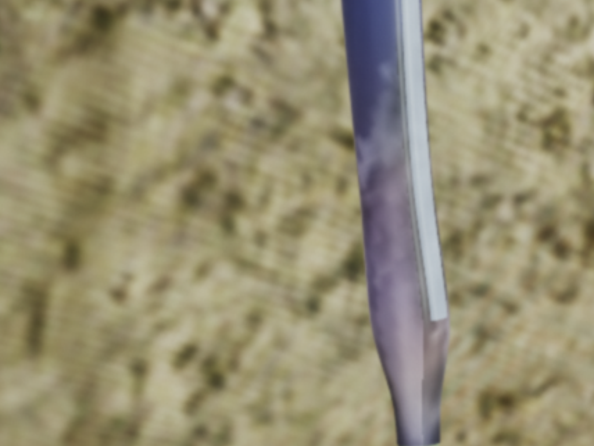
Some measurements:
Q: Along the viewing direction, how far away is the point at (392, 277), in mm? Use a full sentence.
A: Measured from the camera, the point at (392, 277) is 186 mm away.
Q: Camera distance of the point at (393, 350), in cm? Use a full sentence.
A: The depth of the point at (393, 350) is 18.8 cm.
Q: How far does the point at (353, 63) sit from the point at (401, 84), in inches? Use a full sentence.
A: The distance from the point at (401, 84) to the point at (353, 63) is 0.3 in.
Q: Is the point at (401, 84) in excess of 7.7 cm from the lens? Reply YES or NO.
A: YES.
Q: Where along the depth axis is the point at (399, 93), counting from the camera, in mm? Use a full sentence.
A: The range from the camera to the point at (399, 93) is 184 mm.
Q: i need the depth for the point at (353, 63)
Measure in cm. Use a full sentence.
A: Relative to the camera, the point at (353, 63) sits at a depth of 18.7 cm.
